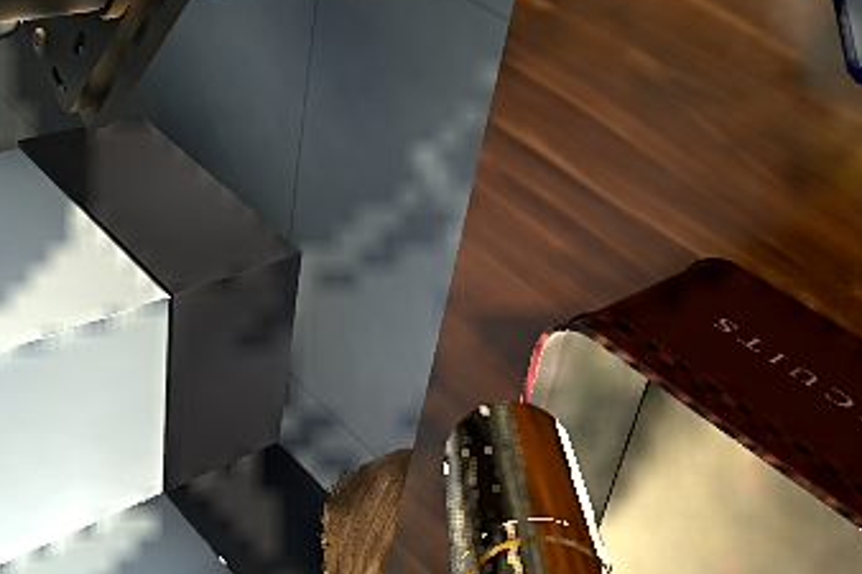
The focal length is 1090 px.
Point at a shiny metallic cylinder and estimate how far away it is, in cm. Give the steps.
Location: (536, 470)
Opposite edges: (446, 499), (578, 471)
Apparent size = sqrt((578 - 446)^2 + (499 - 471)^2) = 135 px
True size: about 2.0 cm
Distance = focal length * true size / apparent size = 1090 * 2.0 / 135 = 16.1 cm
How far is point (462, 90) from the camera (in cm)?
141.2
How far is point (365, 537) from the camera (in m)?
1.662
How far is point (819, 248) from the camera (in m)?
0.262
